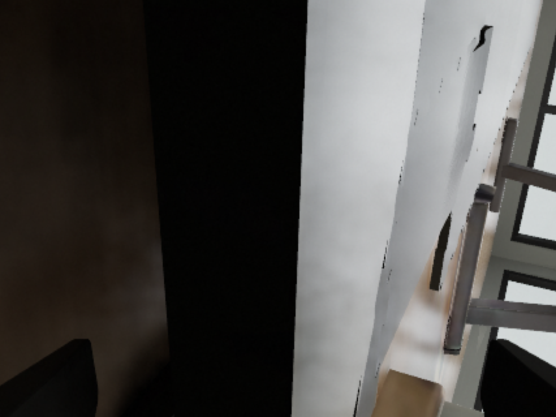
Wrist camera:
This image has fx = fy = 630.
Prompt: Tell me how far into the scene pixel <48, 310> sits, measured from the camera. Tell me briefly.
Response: About 18.4 centimetres.

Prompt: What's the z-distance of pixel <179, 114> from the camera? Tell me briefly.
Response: Estimated at 6.9 centimetres.

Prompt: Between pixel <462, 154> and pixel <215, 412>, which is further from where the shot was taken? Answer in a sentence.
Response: The more distant is pixel <462, 154>.

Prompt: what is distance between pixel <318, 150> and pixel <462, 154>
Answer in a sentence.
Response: I get 94.8 centimetres.

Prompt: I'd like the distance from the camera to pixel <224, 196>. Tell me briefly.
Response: 7.2 centimetres from the camera.

